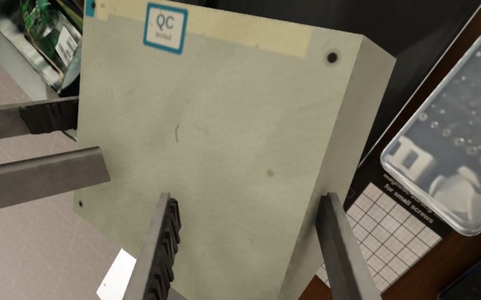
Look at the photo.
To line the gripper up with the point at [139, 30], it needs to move 5.4 centimetres left.
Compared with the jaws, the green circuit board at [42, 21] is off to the left.
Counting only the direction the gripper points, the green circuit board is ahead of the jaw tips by 31.6 centimetres.
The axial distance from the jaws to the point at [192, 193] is 1.5 centimetres.
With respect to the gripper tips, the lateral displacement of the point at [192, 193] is 2.7 centimetres left.
